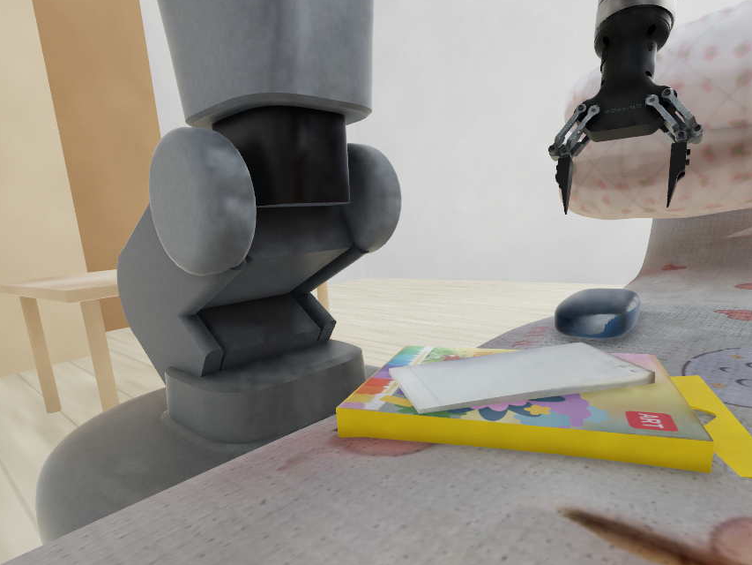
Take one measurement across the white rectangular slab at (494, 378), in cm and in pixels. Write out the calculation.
Physical size ≈ 13.4 cm
Endpoints: (402, 390), (629, 361)
Apparent size = √((629 − 402)² + (390 − 361)²) = 229 px
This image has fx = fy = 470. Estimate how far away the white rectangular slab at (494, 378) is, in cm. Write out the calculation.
Depth = focal length × physical size / apparent size = 470 × 13.4 / 229 = 27.5 cm
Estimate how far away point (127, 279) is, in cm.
68.1
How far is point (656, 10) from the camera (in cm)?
45.5
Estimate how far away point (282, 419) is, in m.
0.551
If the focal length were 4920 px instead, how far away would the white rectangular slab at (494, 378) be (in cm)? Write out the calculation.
Depth = focal length × physical size / apparent size = 4920 × 13.4 / 229 = 287.9 cm
